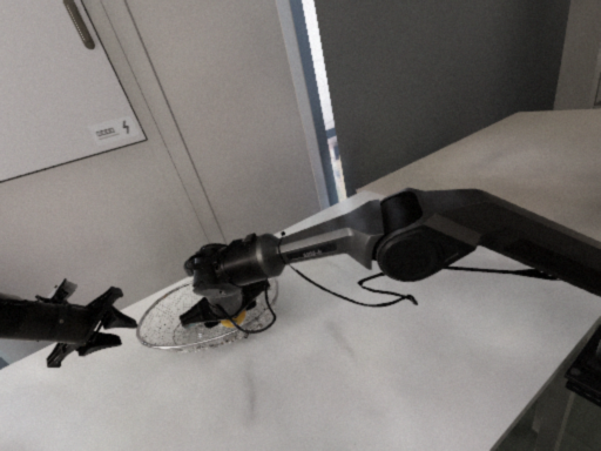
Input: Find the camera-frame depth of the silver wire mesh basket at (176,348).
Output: approx. 51.5 centimeters
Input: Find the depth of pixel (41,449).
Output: approx. 47.7 centimeters
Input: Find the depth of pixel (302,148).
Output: approx. 141.3 centimeters
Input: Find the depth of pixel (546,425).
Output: approx. 76.8 centimeters
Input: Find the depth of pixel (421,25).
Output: approx. 156.4 centimeters
